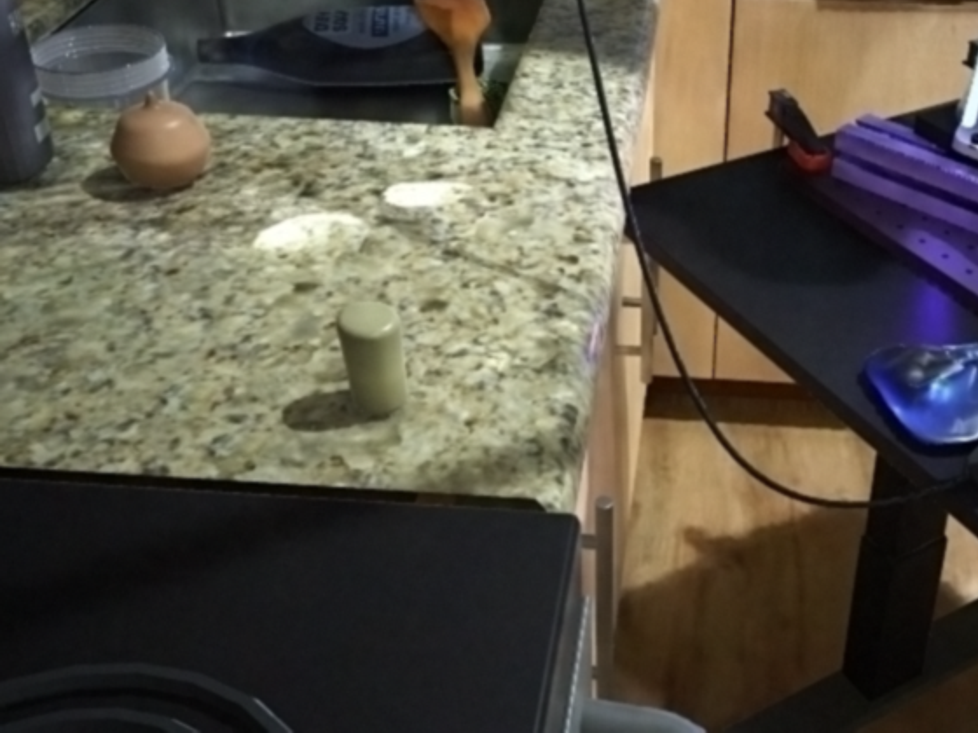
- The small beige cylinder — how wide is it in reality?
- 2.7 cm
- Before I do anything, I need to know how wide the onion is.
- 5.5 cm
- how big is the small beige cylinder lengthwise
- 5.4 cm
